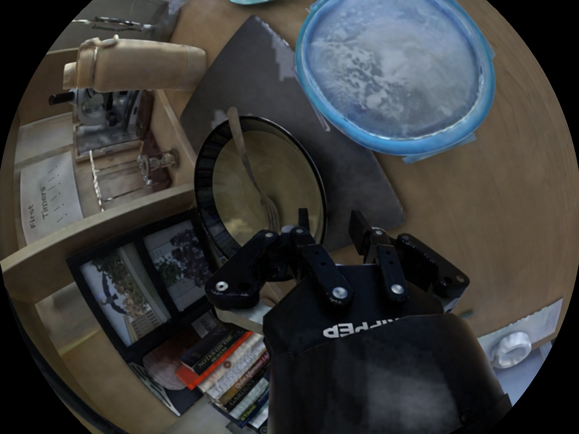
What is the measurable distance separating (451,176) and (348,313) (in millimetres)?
196

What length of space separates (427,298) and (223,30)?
443 mm

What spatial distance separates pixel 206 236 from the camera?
407 mm

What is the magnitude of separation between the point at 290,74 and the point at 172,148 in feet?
1.050

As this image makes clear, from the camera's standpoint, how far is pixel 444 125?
104 millimetres

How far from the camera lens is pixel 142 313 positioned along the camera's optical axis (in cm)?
27.0

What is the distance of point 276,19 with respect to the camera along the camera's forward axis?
0.191 m

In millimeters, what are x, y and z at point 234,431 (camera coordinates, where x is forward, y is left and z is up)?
(267, 128, -504)

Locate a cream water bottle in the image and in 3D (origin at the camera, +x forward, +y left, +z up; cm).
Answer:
(152,57), at (19.0, 21.1, 24.7)

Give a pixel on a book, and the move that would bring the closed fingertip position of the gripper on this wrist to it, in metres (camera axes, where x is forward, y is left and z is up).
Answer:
(257,418), offset (0.074, 0.094, -0.383)

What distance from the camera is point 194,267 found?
37.8 cm

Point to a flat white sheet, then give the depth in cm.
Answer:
(483, 339), 17.2 cm

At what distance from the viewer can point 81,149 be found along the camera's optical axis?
333 mm

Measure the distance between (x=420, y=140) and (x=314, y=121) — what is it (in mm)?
130

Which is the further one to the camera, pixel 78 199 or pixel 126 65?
pixel 78 199

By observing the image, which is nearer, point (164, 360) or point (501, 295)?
point (501, 295)

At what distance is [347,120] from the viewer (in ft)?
0.427

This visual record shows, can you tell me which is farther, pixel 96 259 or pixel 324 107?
pixel 96 259

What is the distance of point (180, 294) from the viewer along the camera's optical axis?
343 millimetres

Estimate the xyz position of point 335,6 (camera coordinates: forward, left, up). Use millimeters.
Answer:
(101, -39, 179)
